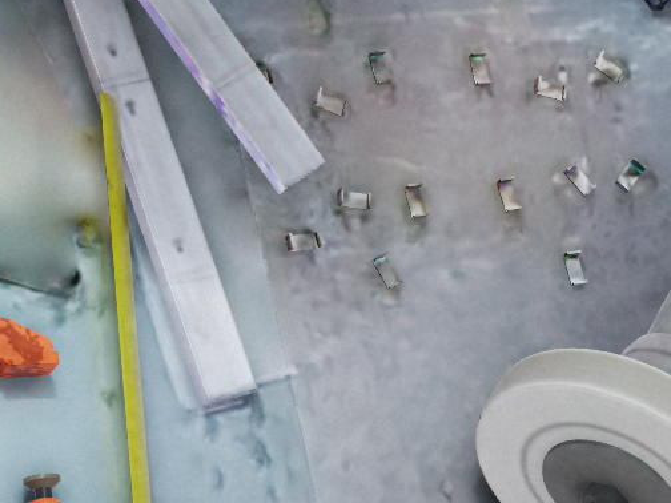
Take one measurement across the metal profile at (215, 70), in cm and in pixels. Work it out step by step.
Real size ≈ 2.7 cm
Endpoints: (198, 83), (244, 49)
Apparent size = √((244 − 198)² + (83 − 49)²) = 57 px
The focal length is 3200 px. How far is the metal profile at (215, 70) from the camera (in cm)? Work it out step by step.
Depth = focal length × real size ÷ apparent size = 3200 × 2.7 ÷ 57 = 151.6 cm
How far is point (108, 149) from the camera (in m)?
1.481
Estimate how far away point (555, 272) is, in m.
1.559
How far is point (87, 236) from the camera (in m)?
1.476
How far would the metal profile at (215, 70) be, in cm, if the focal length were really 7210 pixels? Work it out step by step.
Depth = focal length × real size ÷ apparent size = 7210 × 2.7 ÷ 57 = 341.5 cm
